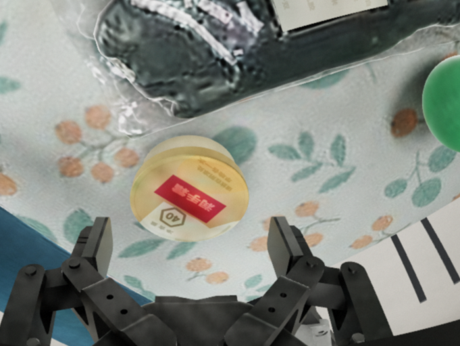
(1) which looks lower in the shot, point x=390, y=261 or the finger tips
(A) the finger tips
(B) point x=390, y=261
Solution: B
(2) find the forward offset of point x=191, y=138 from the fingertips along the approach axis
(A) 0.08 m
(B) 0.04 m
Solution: B
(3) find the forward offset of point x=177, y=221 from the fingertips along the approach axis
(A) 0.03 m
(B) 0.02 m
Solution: A
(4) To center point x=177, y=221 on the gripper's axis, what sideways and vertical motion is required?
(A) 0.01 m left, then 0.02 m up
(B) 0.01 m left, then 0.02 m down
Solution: B
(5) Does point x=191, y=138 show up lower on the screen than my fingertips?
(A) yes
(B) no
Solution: B
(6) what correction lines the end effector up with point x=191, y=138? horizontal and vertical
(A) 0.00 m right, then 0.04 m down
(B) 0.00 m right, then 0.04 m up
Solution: B
